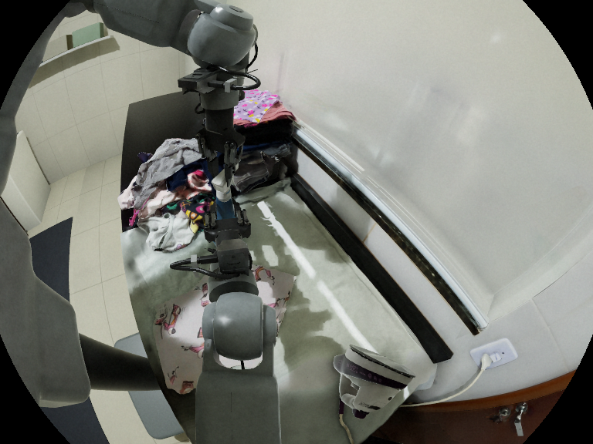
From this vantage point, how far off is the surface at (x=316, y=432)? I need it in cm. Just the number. 31.6
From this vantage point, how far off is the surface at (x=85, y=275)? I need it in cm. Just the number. 109.0
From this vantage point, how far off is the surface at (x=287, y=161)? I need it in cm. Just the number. 77.4
